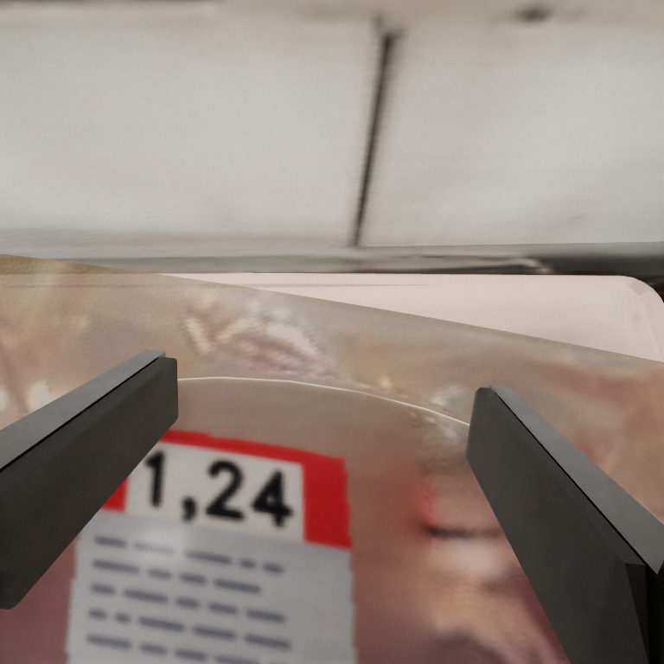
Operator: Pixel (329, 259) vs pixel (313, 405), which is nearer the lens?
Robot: Pixel (313, 405) is in front.
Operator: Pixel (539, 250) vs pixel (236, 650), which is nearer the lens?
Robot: Pixel (236, 650) is in front.
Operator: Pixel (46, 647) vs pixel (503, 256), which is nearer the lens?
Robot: Pixel (46, 647) is in front.
